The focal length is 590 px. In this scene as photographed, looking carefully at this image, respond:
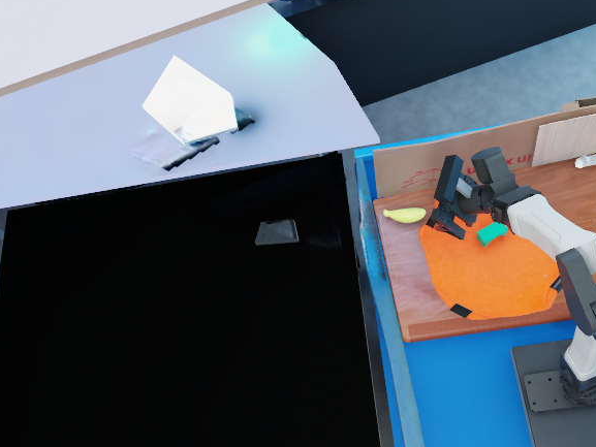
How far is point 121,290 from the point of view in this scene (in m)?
1.455

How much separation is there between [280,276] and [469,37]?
132.1cm

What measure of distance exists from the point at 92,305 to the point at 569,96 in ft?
6.024

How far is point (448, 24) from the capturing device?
2063 mm

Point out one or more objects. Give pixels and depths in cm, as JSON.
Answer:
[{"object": "cardboard panel", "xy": [408, 165], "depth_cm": 127.5}]

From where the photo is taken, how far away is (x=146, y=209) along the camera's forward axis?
5.027 ft

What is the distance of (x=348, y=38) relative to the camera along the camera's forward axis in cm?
199.5

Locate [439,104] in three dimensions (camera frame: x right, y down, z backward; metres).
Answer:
(0.564, -0.471, -2.294)

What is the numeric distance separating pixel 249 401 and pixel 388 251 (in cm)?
44.6

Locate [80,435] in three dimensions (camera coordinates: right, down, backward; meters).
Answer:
(-0.474, 0.464, -1.335)

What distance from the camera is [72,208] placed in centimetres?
158.0

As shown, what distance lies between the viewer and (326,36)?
1960 mm

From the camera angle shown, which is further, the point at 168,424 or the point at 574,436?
the point at 168,424

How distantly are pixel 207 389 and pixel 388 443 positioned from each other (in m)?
0.795

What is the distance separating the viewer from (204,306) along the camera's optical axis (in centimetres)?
139.3

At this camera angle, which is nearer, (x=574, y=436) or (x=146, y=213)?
(x=574, y=436)

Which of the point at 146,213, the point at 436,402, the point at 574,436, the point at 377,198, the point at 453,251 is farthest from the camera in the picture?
the point at 146,213

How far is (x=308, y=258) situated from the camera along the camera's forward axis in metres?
1.385
